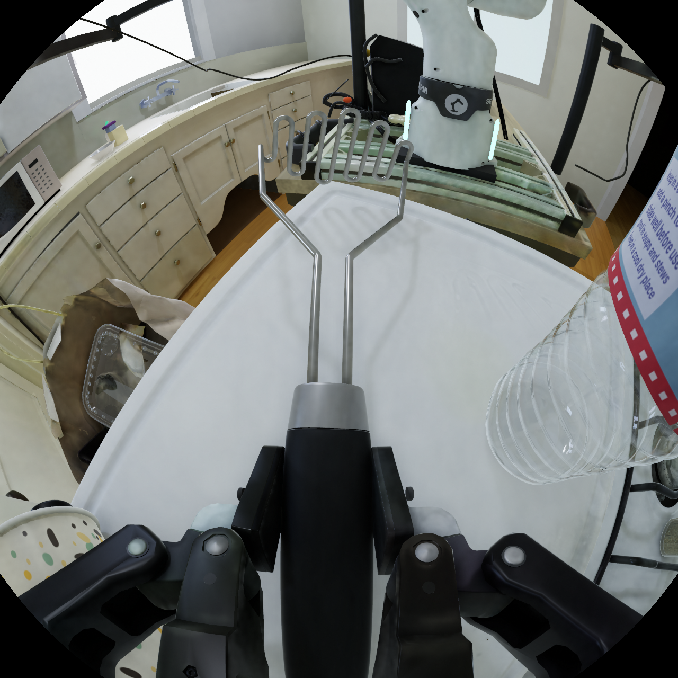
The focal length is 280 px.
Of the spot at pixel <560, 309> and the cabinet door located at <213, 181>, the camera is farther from the cabinet door located at <213, 181>.
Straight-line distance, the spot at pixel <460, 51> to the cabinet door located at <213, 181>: 147.3 centimetres.
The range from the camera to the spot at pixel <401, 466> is 11.8 centimetres.
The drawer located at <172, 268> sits 131.8 centimetres from the camera.
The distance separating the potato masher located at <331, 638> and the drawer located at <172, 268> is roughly 161.9 centimetres.
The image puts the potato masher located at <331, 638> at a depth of 5.1 centimetres.
